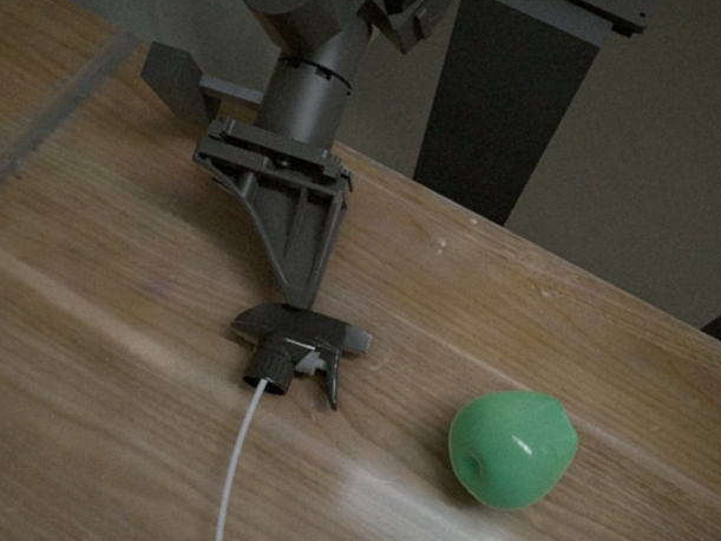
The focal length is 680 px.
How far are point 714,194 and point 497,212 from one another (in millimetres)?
1011

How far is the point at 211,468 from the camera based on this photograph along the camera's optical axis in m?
0.431

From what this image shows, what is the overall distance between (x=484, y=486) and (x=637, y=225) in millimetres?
1346

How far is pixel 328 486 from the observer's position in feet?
1.418

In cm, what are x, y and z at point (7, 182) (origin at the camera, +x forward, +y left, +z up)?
(50.9, 26.4, 6.6)

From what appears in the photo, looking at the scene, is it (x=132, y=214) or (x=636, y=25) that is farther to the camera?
(x=636, y=25)

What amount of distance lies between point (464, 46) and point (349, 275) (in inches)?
13.12

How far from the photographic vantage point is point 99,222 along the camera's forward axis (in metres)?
0.501

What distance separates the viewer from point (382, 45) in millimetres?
1768

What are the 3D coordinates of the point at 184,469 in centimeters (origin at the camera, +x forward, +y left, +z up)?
(42.9, 11.1, -12.5)

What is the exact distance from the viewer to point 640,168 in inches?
65.43

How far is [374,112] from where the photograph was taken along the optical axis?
1.669 metres

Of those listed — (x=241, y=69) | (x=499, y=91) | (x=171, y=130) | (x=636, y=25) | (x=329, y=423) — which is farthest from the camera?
(x=241, y=69)

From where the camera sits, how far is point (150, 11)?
92.8 cm

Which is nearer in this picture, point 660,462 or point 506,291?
point 660,462

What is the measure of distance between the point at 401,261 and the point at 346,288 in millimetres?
48

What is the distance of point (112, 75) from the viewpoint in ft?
1.841

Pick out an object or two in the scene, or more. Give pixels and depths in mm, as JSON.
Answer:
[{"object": "black spray nozzle", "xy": [283, 349], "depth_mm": 438}, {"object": "green toy apple", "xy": [504, 470], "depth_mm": 382}]
